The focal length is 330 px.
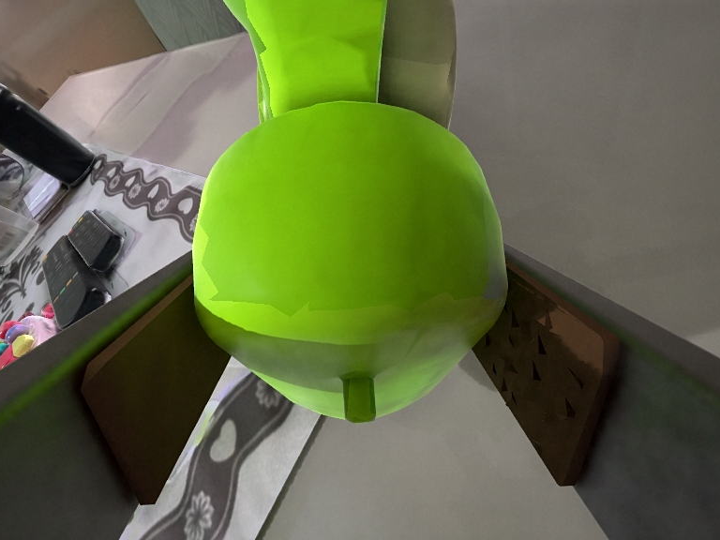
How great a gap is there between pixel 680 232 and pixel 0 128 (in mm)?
750

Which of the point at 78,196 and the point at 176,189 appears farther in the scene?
the point at 78,196

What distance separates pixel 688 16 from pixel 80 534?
31.5 cm

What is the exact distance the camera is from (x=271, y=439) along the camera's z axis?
0.601ft

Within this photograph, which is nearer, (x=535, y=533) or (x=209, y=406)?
(x=535, y=533)

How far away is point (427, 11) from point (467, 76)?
0.229 metres

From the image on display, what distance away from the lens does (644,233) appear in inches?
5.92

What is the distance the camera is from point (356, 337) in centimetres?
4.0

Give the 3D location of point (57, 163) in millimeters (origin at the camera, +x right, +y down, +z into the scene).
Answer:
(-486, -170, 516)

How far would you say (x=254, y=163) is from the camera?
0.141 ft

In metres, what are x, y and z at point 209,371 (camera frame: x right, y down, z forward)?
(-0.030, 0.021, 0.065)

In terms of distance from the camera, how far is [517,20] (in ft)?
0.815

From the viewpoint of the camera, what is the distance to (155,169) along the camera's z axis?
0.423m

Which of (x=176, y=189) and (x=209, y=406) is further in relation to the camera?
(x=176, y=189)

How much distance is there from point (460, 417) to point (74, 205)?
623 millimetres

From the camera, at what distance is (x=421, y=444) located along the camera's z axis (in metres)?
0.151

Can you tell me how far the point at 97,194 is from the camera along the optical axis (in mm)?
477
